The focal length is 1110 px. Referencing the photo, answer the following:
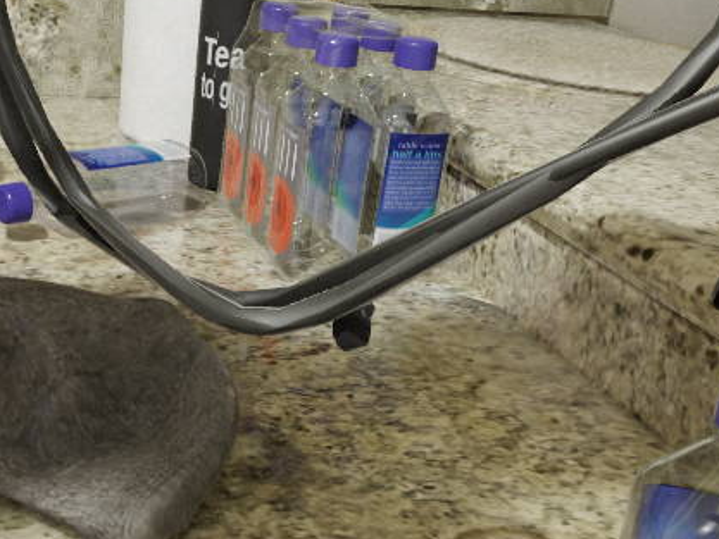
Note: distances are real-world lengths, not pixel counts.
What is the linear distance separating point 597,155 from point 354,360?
54.7 cm

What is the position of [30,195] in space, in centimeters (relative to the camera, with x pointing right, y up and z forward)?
(-24.7, 5.6, 81.8)

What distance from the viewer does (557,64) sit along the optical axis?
1145mm

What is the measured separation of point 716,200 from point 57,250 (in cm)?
46.8

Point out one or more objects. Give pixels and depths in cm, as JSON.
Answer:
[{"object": "grey towel", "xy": [112, 414], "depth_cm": 55.4}]

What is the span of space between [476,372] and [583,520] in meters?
0.167

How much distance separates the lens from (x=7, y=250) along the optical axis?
2.682 ft

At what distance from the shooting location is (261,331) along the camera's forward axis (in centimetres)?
19.6

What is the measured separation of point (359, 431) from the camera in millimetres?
638

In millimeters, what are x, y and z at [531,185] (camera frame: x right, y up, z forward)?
(28, 14, 187)

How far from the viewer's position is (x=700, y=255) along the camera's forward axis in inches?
25.53

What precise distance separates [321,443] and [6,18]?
0.423m

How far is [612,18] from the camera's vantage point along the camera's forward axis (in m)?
1.549

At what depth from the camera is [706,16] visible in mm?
1607

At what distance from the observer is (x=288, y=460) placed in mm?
597
